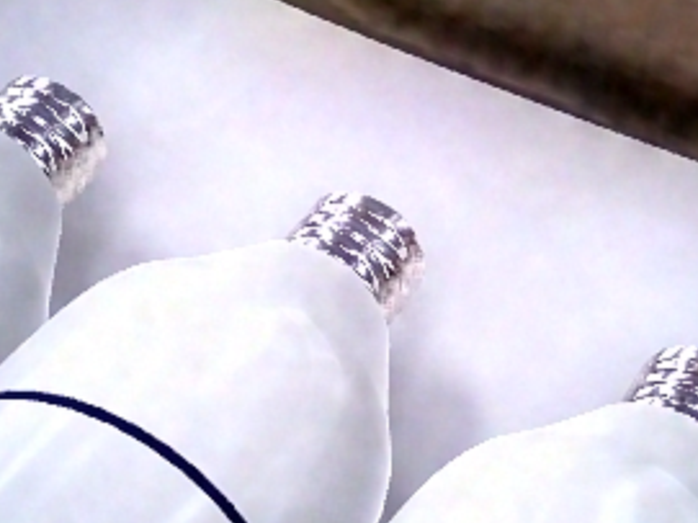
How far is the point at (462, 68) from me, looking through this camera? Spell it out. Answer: Forty-eight centimetres.
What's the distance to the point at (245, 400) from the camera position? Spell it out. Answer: Thirty-four centimetres.
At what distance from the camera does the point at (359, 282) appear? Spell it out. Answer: Thirty-nine centimetres.
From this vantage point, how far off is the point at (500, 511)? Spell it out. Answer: Thirty-three centimetres.
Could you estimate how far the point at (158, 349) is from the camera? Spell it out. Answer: Thirty-five centimetres.
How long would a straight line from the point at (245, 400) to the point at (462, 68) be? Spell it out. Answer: Fifteen centimetres.
